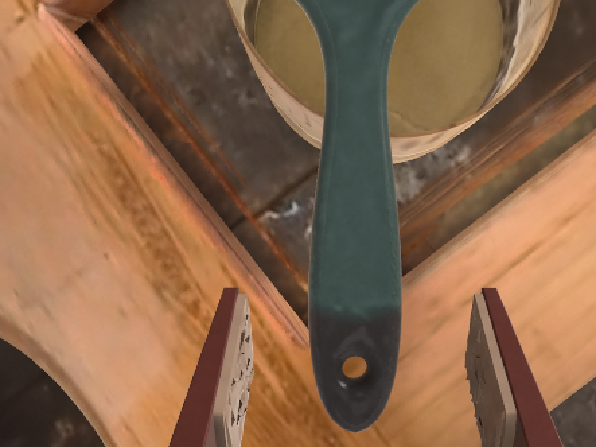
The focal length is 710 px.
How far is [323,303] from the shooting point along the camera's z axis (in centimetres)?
18.7

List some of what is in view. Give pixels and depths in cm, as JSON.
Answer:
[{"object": "green handled paint brush", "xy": [350, 20], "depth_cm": 18.6}]

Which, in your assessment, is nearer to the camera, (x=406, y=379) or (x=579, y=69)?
(x=406, y=379)

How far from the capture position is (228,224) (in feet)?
1.040

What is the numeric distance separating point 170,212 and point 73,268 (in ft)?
0.141

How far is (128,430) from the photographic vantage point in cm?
27.5

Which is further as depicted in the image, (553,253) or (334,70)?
(553,253)

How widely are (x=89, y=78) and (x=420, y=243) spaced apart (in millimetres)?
152

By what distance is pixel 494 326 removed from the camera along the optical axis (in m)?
0.151

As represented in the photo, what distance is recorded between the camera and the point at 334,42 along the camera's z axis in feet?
0.609

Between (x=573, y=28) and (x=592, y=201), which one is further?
(x=573, y=28)

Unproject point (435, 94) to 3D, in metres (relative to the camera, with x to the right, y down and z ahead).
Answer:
(0.053, -0.050, 0.273)

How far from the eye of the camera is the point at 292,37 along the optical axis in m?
0.276

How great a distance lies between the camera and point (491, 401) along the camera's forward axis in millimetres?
142

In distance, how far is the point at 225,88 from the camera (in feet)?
1.041

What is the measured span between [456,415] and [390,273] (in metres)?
0.105

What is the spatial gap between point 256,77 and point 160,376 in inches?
5.29

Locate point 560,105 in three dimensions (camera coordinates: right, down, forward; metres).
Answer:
(0.116, -0.052, 0.309)
